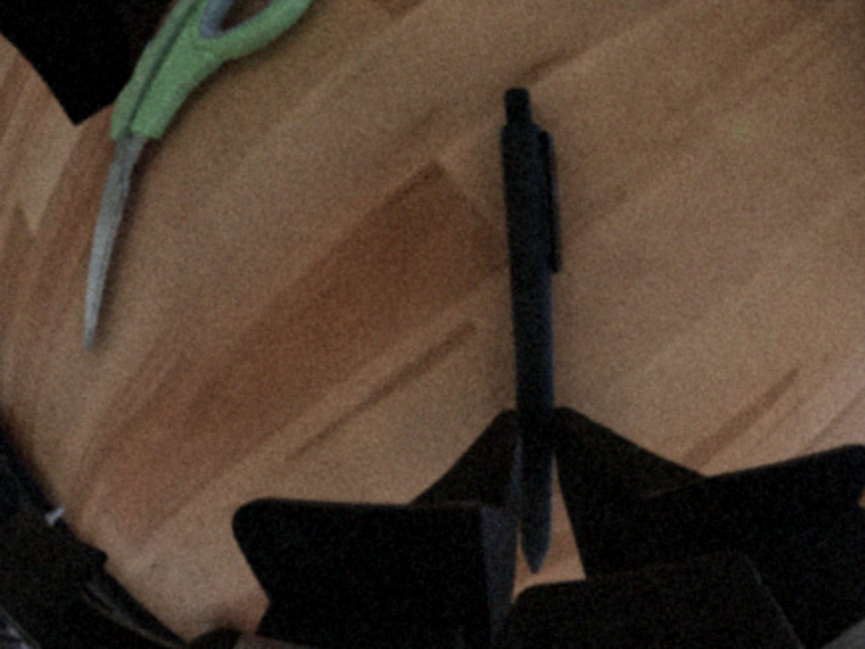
Q1. What lateral offset do the fingertips have to make up to be aligned with the green scissors @ [185, 48]?
A1. Roughly 11.4cm left.

Q2. Advance the TCP 2cm along its approach direction: would it remain short of the green scissors @ [185, 48]?
A2. No

Q3. Up or down, and how much, to bring the fingers in line with the green scissors @ [185, 48] in the wrist camera picture?
A3. Go 12.4cm up.

